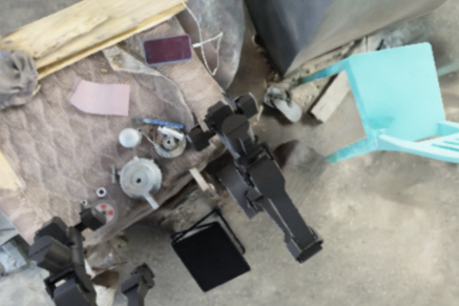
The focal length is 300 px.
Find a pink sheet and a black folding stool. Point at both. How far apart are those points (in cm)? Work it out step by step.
Pink sheet: at (106, 94), depth: about 99.5 cm
Black folding stool: at (218, 255), depth: about 130.6 cm
Offset across the image: about 74.9 cm
Depth offset = 130.6 - 99.5 = 31.1 cm
Distance = sqrt(offset across the image^2 + depth offset^2) = sqrt(74.9^2 + 31.1^2) = 81.1 cm
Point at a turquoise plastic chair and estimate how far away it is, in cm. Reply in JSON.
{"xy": [411, 92], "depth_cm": 109.3}
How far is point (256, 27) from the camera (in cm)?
146.6
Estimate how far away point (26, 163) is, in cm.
99.9
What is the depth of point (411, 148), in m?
0.915
